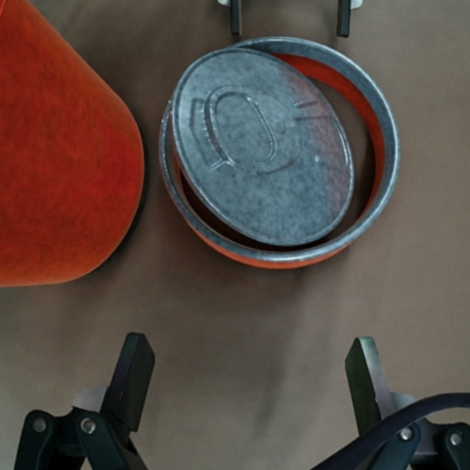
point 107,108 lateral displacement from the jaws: 9.1 cm left
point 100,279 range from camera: 21.2 cm
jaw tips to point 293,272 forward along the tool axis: 8.4 cm
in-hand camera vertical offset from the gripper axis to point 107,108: 7.8 cm up
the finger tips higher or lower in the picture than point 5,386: higher
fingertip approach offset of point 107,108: 9.2 cm
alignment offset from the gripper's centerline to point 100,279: 13.2 cm left, 5.9 cm down
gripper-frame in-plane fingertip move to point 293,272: 3.1 cm right, 4.7 cm down
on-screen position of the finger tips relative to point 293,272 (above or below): below
